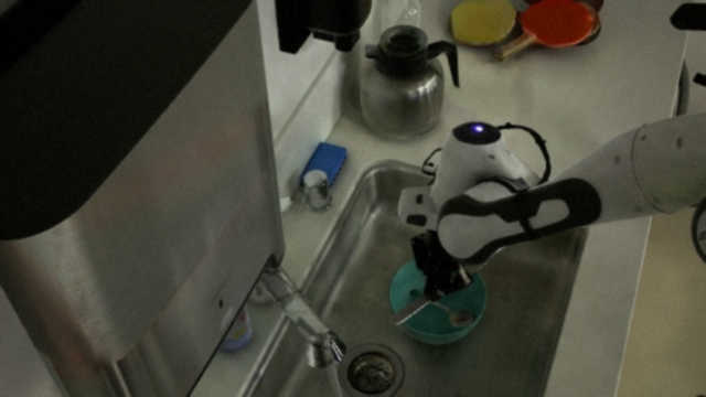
The distance between the lens and the spot at column 178, row 323 is 0.74 metres.
Looking at the steel cylinder seen at column 319, row 190 and the red table tennis paddle seen at column 547, row 22, what sits nearer the lens is the steel cylinder.
Between the steel coffee pot seen at column 408, row 88 and the yellow table tennis paddle seen at column 488, row 19, the object deeper in the scene is the yellow table tennis paddle.
